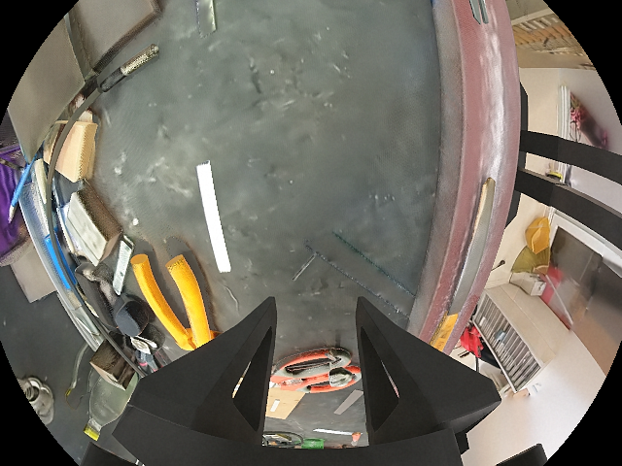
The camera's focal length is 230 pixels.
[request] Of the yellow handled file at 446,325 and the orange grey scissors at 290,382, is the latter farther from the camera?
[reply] yep
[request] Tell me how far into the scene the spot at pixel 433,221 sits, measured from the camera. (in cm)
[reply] Maybe 14.4 centimetres.
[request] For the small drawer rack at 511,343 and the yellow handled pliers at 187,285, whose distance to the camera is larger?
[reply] Probably the small drawer rack.
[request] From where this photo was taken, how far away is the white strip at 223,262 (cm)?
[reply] Maybe 16.0 centimetres.
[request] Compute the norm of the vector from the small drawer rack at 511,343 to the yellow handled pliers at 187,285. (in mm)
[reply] Somewhere around 1497 millimetres.
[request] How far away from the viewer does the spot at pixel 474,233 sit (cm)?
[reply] Approximately 11.4 centimetres.
